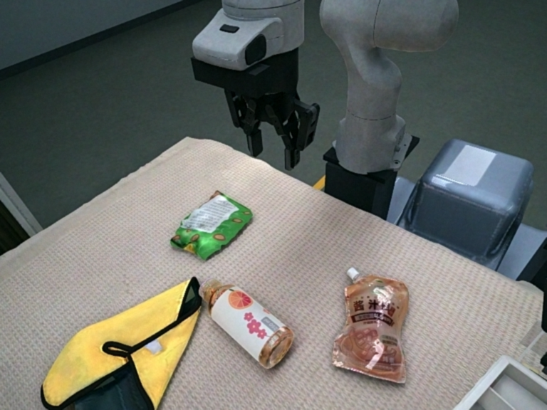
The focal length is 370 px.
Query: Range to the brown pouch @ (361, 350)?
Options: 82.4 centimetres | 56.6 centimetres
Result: 56.6 centimetres
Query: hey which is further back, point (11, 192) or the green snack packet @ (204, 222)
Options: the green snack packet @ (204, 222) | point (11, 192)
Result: point (11, 192)
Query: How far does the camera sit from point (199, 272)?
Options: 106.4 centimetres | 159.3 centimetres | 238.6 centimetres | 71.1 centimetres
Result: 71.1 centimetres
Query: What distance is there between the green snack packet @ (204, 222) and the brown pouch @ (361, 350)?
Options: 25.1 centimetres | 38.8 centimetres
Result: 38.8 centimetres
